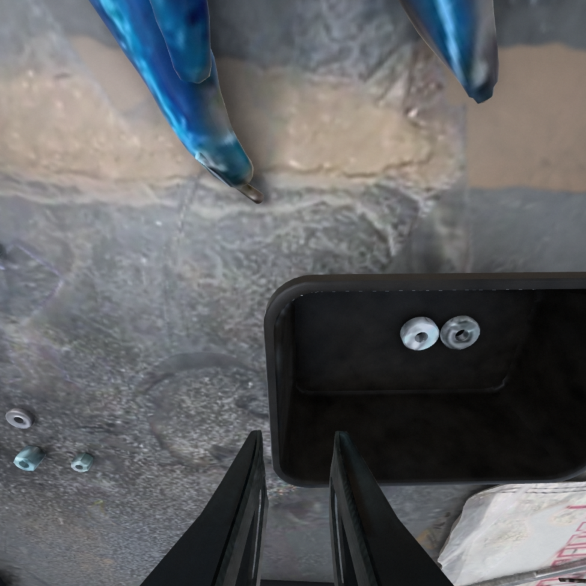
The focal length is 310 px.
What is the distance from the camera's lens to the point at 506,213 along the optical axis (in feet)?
0.54

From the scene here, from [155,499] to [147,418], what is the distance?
0.11m

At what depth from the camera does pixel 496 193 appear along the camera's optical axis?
161mm

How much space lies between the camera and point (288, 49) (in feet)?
0.45

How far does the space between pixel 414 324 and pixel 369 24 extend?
0.15m

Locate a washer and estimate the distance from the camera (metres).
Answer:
(13,419), 0.233 metres

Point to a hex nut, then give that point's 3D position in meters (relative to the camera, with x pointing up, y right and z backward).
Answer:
(23,461), at (-0.134, -0.213, -0.250)

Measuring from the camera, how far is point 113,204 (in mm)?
164

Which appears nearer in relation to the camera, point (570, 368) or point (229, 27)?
point (229, 27)

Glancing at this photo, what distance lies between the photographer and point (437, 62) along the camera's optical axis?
0.452 ft

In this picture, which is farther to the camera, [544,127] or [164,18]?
[544,127]

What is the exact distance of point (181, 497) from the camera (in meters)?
0.28

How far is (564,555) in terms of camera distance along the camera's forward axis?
332mm

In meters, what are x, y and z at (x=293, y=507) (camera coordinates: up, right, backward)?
(-0.201, 0.000, -0.292)

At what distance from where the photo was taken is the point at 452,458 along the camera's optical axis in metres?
0.18

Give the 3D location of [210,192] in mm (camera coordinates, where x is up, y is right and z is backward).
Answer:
(52, -43, -161)

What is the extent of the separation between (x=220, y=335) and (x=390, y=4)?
7.35 inches

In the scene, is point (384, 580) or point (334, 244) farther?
point (334, 244)

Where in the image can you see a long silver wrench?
[567,570]

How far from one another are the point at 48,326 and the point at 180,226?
11.3 cm
